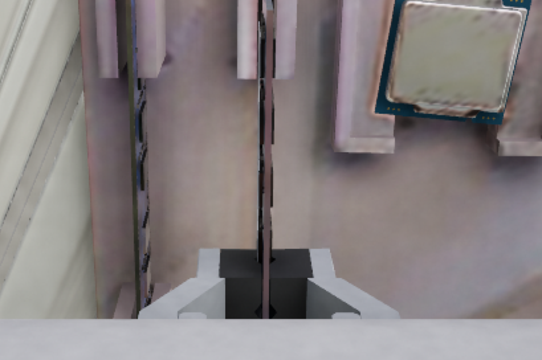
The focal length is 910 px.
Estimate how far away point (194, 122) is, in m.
0.271
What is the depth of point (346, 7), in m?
0.246
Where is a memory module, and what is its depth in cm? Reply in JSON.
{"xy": [141, 204], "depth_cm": 25.7}
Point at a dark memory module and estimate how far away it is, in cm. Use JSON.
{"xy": [264, 248], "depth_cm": 19.8}
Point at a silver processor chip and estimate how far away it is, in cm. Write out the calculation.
Location: (433, 78)
Endpoints: (387, 42), (515, 65)
Span in pixels = √((515 − 387)² + (65 − 42)²) = 130 px
Physical span ≈ 3.6 cm
Depth = focal length × physical span / span in pixels = 910 × 3.6 / 130 = 25.2 cm
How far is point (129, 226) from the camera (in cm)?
28.5
